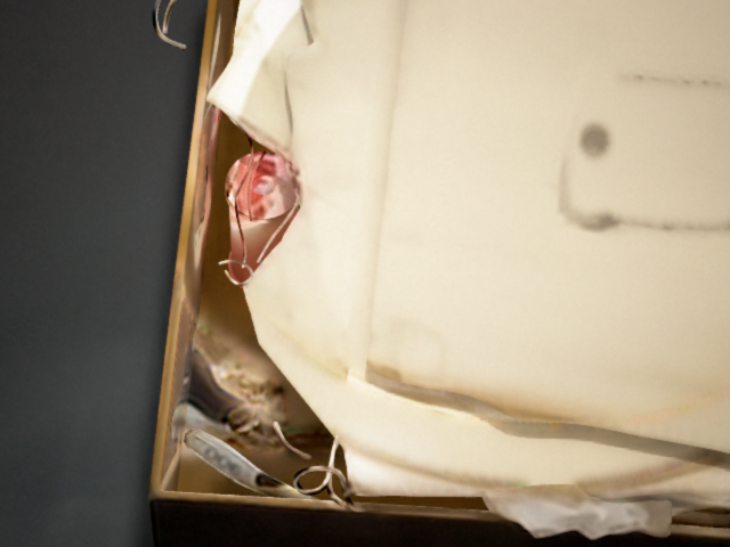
From the viewpoint of this photo, the surface at (152, 373) is 55.9 cm away.
The surface at (654, 334) is at a depth of 50.0 cm.
Along the camera's viewing axis, the surface at (408, 247) is 50.9 cm out.
From where the picture was taken, the surface at (79, 507) is about 54.4 cm away.
Along the camera's viewing axis, the surface at (333, 13) is 53.9 cm out.
The estimated depth of the surface at (543, 448) from the camera is 49.3 cm.
